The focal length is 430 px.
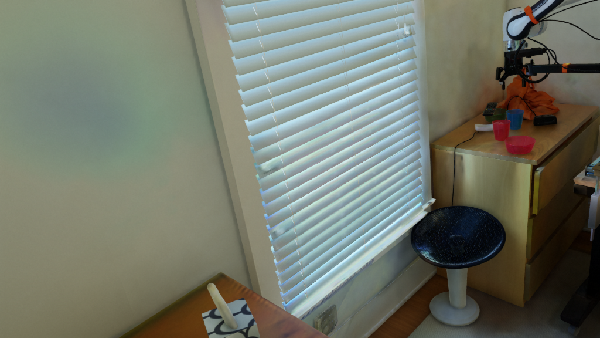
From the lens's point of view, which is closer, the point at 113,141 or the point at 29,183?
the point at 29,183

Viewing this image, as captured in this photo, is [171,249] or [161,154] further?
[171,249]

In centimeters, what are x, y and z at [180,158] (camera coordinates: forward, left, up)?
(120.4, 33.3, 3.0)

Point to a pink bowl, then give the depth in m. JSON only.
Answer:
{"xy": [518, 147], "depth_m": 1.793}

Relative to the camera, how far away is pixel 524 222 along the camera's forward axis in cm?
187.8

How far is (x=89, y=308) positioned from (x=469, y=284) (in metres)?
1.822

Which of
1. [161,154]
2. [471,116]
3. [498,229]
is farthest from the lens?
[471,116]

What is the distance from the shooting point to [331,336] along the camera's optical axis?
6.009ft

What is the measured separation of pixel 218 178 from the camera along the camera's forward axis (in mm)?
1302

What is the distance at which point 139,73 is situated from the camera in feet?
3.552

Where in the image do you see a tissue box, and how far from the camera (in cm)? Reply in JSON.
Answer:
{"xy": [235, 319], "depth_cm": 92.7}

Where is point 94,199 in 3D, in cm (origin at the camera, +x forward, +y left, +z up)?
(106.4, 50.7, -7.6)

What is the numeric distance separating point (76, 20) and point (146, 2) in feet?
0.575

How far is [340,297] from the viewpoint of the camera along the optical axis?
6.042 feet

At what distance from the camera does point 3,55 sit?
34.87 inches

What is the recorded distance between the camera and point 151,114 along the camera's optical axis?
1.124 metres

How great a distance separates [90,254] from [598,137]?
249.9 cm

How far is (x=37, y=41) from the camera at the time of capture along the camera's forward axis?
92.2 cm

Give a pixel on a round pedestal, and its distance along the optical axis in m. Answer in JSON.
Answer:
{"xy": [483, 236], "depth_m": 1.944}

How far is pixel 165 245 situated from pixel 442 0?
1606 mm
